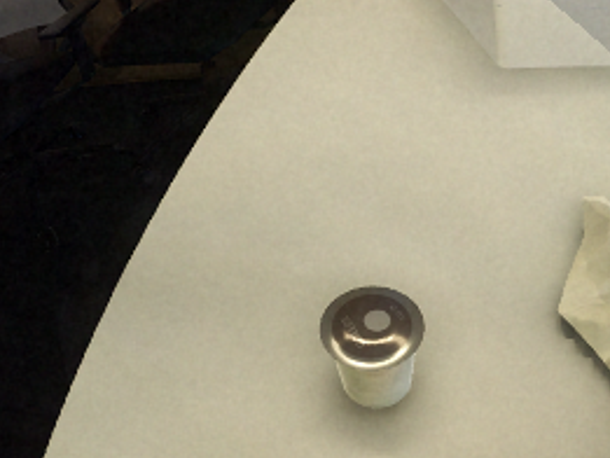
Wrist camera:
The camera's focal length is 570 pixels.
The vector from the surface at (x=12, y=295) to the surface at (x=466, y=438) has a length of 62 in.
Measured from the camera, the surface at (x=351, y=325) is 10 in away.
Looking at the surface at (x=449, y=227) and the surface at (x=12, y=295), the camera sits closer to the surface at (x=449, y=227).
